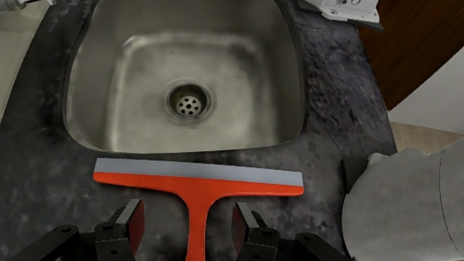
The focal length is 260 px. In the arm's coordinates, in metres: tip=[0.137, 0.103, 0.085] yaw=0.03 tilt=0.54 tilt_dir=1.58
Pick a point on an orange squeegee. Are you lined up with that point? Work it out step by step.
Orange squeegee: pixel (226, 181)
Where the gripper would land: (186, 233)
Gap right in the image ≈ 0.041 m
Gap up in the image ≈ 0.056 m
Image right, in the arm's axes = (cos(yaw), sin(yaw)) = (cos(0.03), sin(0.03)) = (1.000, 0.030)
Image up, in the arm's axes = (-sin(yaw), cos(yaw)) = (-0.030, 1.000)
Move = gap right · image right + gap up · image up = 0.041 · (1.000, 0.030) + 0.056 · (-0.030, 1.000) = (0.039, 0.057) m
Target = tip + move = (0.137, 0.103) + (0.039, 0.057) = (0.176, 0.160) m
Distance to move = √(0.039² + 0.057²) = 0.069 m
Lined up (within 0.02 m)? 0.069 ≥ 0.02, so no
